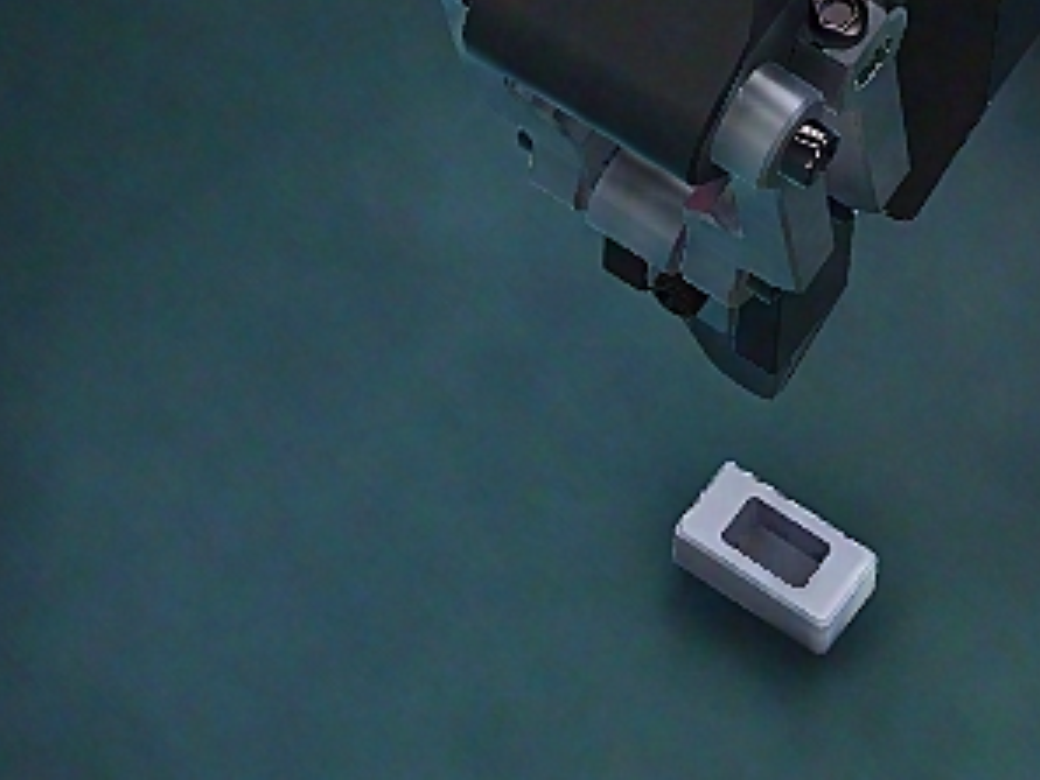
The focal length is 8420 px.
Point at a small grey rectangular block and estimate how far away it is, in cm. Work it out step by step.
Position in the image: (814, 582)
Opposite edges: (693, 505), (856, 611)
Apparent size = √((856 - 693)² + (611 - 505)²) = 194 px
True size ≈ 2.1 cm
Distance from the camera = focal length × true size / apparent size = 8420 × 2.1 / 194 = 91.1 cm
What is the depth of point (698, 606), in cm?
89.5
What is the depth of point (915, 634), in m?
0.894
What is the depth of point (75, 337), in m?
0.910
